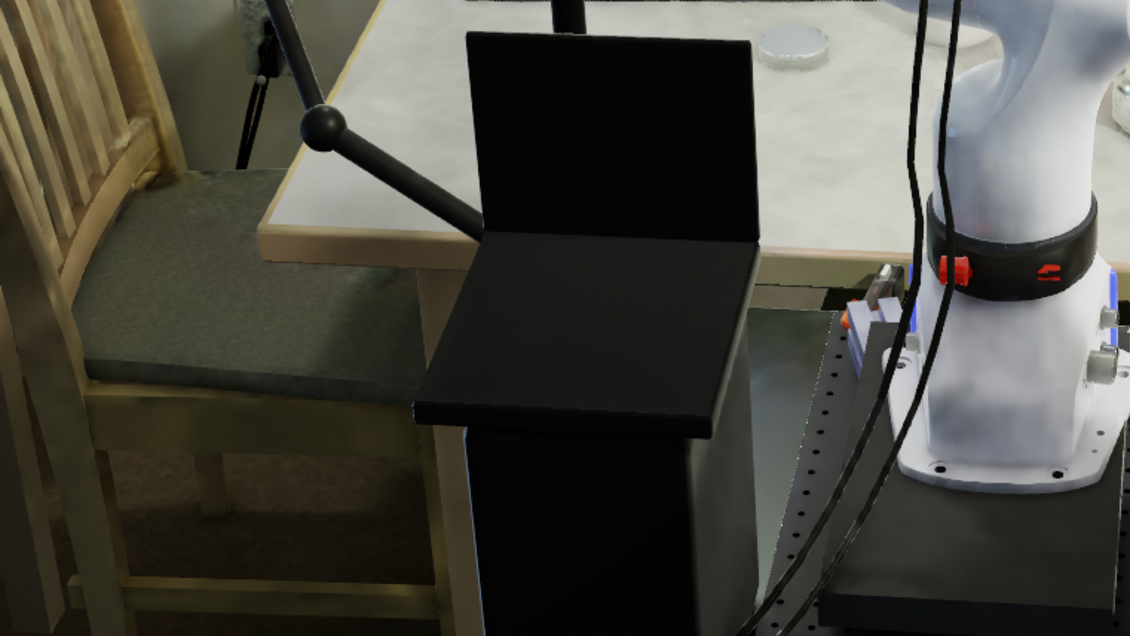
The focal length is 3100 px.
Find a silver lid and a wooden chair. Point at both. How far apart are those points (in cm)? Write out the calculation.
Silver lid: pixel (807, 52), depth ≈ 275.0 cm
Wooden chair: pixel (266, 332), depth ≈ 298.0 cm
Difference in the image plane ≈ 57.8 cm
Depth difference = 298.0 - 275.0 = 23.0 cm
Straight-line distance = sqrt(difference in the image plane^2 + depth difference^2) = sqrt(57.8^2 + 23.0^2) = 62.2 cm
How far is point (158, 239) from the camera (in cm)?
313.7
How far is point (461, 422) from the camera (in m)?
1.83
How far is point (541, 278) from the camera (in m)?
1.94
